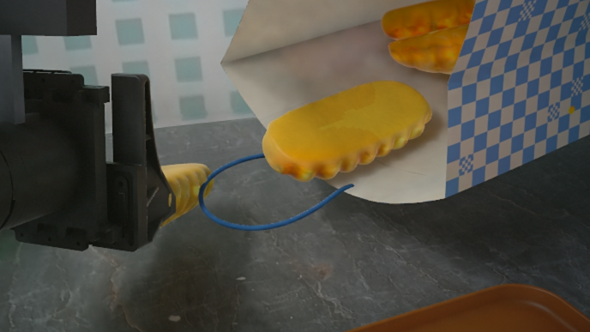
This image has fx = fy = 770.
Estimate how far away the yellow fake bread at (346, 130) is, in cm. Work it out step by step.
Actual size ≈ 6.0 cm
Edge pixels: (333, 94), (359, 164)
Size in the image = sqrt((359 - 333)^2 + (164 - 94)^2) = 75 px
Depth = focal length * actual size / size in the image = 770 * 6.0 / 75 = 61.6 cm
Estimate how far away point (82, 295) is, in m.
0.547
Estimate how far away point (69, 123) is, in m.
0.422
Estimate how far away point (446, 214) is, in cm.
60.5
